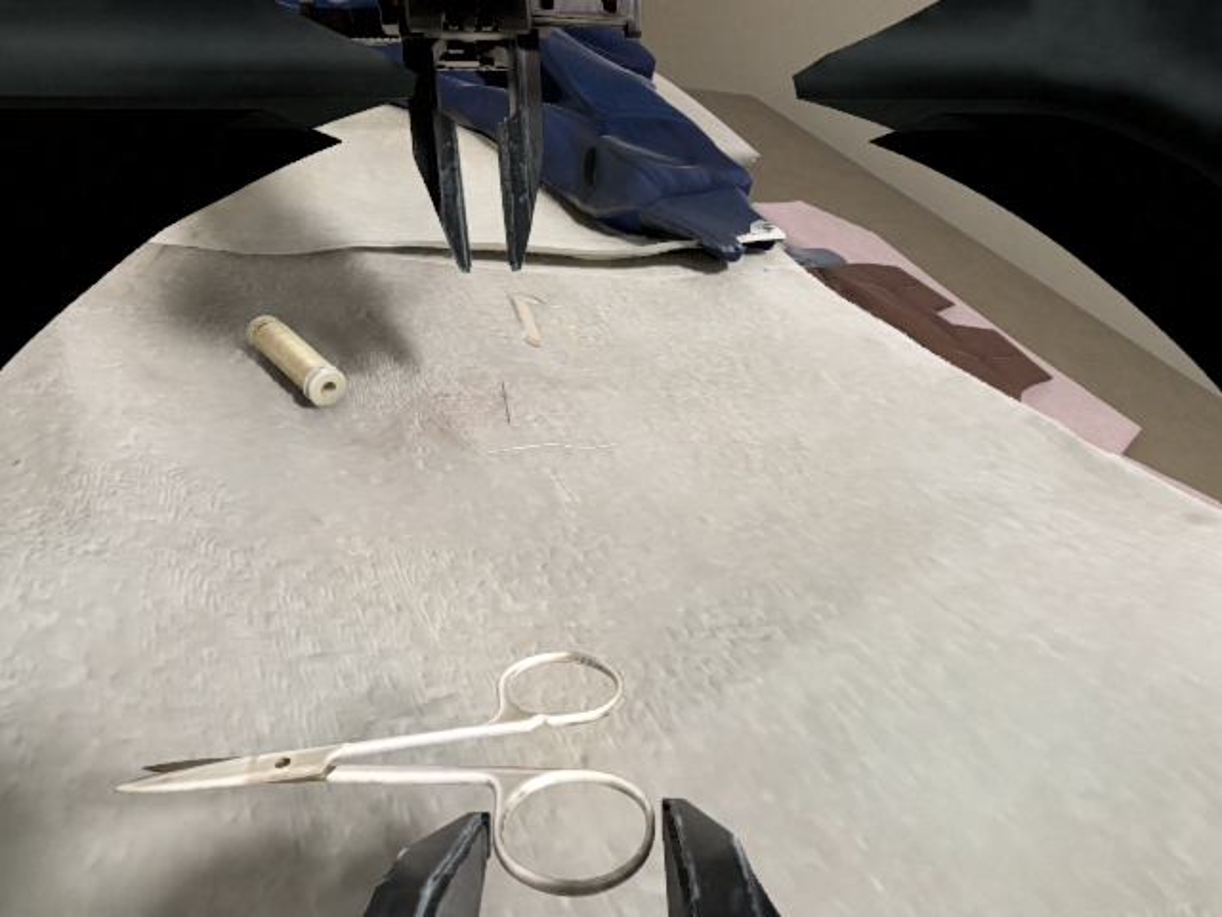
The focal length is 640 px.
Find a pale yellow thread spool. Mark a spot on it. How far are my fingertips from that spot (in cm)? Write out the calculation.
Where the fingertips would meet: pixel (574, 813), depth ≈ 10.0 cm
Pale yellow thread spool: pixel (272, 339), depth ≈ 29.2 cm
Forward = object depth − fingertip depth = 29.2 − 10.0 = 19.2 cm
Right of the fingertips ≈ -14.8 cm
Down from the fingertips ≈ -11.0 cm
Total distance = √(forward² + right² + down²) = √(19.2² + (-14.8)² + (-11.0)²) = 26.6 cm
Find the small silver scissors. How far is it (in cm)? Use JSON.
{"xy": [210, 774], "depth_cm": 10.2}
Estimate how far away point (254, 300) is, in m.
0.337
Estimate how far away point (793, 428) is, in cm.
35.0
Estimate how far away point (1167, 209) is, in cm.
1.3
